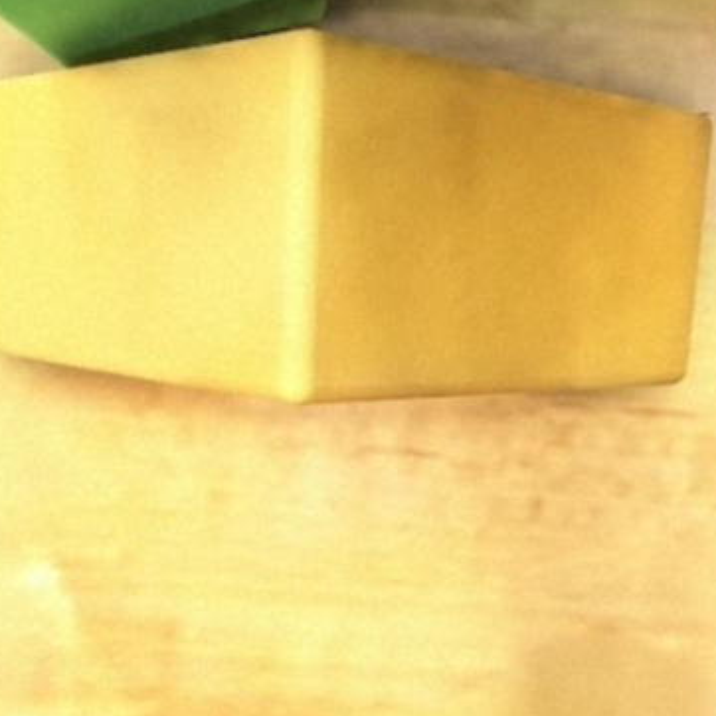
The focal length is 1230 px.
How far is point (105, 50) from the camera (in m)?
0.16
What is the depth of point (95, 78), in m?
0.15
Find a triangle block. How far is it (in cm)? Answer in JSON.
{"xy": [428, 228], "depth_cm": 13.4}
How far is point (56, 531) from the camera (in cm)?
17.8
